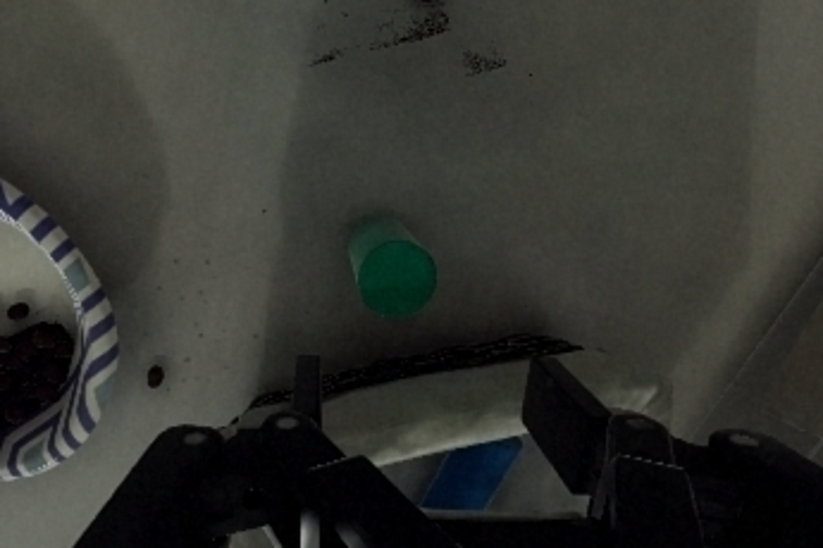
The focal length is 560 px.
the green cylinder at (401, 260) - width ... 2.7 cm
